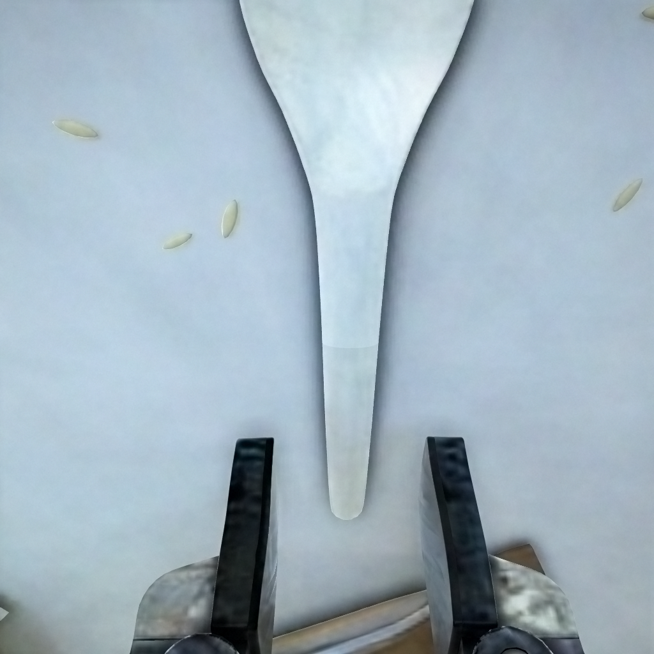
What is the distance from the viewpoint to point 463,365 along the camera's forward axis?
146 mm

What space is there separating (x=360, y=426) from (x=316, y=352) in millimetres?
19

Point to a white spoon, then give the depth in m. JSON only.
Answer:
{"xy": [365, 100], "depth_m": 0.112}

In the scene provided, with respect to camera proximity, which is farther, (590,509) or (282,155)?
(590,509)

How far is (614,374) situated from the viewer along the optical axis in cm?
14.7

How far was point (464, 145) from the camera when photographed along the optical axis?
0.390 ft

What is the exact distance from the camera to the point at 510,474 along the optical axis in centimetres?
16.4

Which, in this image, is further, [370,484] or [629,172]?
[370,484]

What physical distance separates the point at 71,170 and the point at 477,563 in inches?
3.80

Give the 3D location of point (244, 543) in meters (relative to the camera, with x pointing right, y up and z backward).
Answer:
(-0.013, -0.034, -0.107)

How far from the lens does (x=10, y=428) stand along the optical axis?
0.512 feet

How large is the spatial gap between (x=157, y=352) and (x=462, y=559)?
7.6cm

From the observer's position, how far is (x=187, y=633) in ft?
0.33

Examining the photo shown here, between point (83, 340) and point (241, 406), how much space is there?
0.04 metres

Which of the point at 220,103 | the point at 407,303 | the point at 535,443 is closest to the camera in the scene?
the point at 220,103

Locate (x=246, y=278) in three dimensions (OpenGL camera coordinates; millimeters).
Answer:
(-16, 10, -134)

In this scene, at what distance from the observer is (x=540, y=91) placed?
11.4cm

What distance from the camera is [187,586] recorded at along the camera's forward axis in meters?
0.10
